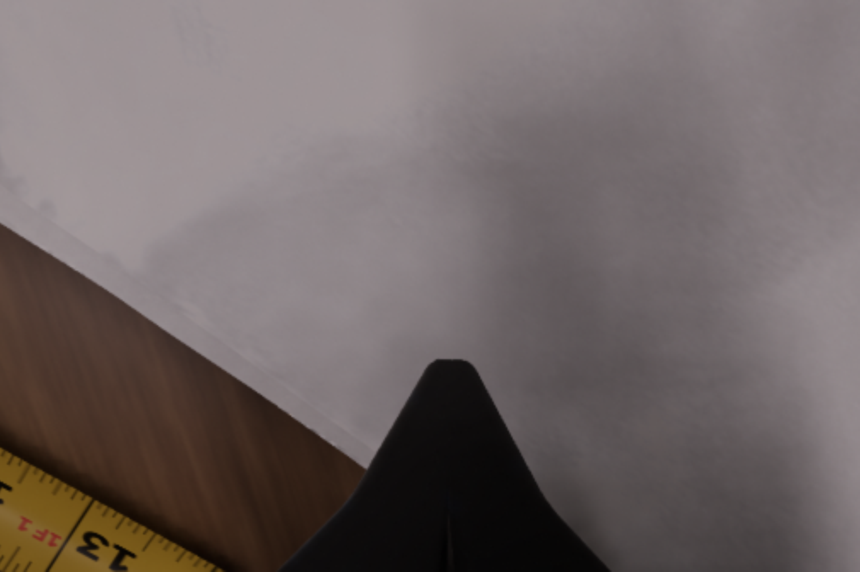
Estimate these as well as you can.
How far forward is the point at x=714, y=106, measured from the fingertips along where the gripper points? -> 9.3 centimetres.
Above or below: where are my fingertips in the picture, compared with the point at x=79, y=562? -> Above.
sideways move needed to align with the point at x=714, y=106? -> Right: 4.8 centimetres.
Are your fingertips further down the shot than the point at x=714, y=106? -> Yes.
